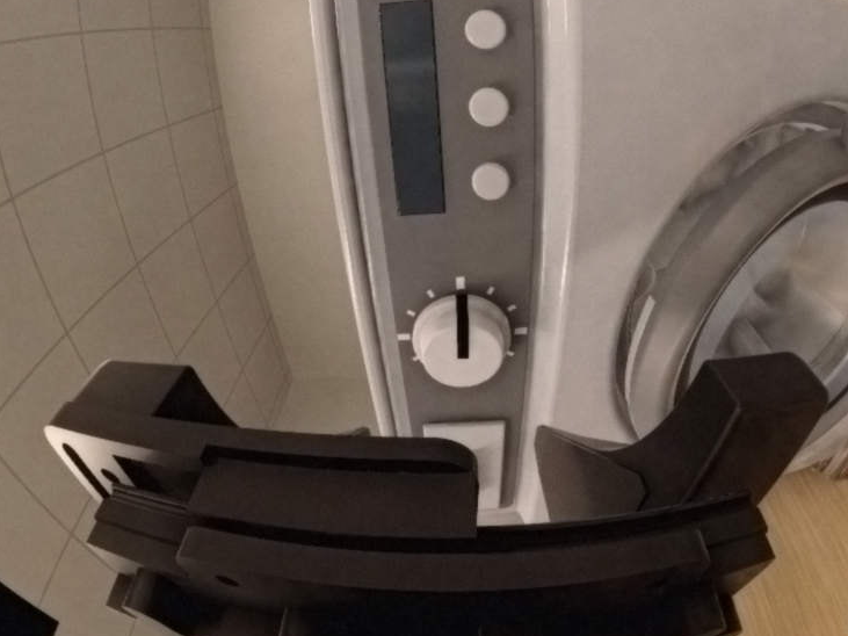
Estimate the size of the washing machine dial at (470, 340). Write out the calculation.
Physical size ≈ 4.8 cm
Opposite edges: (412, 340), (510, 340)
Apparent size = 510 − 412 = 98 px
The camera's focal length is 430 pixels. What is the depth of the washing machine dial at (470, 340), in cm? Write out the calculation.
Distance = focal length × physical size / apparent size = 430 × 4.8 / 98 = 21.1 cm
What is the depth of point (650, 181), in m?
0.162
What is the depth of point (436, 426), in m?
0.249
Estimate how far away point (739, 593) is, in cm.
23.6
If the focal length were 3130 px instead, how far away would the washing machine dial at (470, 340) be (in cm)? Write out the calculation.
Distance = focal length × physical size / apparent size = 3130 × 4.8 / 98 = 153.3 cm
